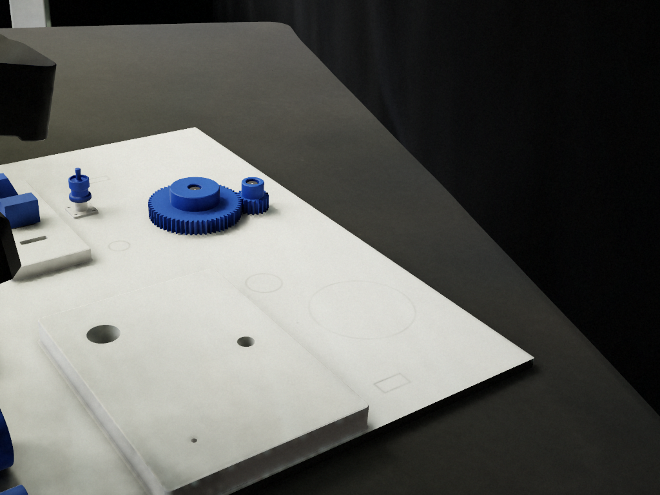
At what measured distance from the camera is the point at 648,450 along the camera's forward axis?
0.435m

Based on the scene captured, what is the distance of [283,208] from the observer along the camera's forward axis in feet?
2.066

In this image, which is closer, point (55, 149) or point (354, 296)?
point (354, 296)

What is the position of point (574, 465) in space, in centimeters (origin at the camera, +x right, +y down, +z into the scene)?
(11.5, 10.2, 42.4)

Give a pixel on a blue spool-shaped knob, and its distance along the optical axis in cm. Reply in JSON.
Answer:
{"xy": [80, 181], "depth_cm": 59.8}

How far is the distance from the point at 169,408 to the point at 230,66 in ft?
1.876

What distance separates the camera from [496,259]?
594 mm

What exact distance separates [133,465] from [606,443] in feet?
0.736

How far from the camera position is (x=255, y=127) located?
77.8cm

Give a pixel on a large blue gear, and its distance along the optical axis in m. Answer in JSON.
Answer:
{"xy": [194, 205], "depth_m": 0.594}

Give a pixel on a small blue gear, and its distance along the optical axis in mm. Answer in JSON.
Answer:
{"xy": [254, 193], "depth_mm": 614}

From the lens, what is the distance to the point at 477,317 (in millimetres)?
531

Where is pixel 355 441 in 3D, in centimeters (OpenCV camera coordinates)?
(1.2, 9.1, 42.4)

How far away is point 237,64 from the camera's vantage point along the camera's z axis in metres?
0.930

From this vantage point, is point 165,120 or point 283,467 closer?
point 283,467

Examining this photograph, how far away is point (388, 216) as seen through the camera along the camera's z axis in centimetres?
64.1

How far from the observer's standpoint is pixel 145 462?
0.382 metres

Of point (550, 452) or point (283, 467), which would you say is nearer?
point (283, 467)

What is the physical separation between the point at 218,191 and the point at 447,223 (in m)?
0.162

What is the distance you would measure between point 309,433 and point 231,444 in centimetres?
3.5
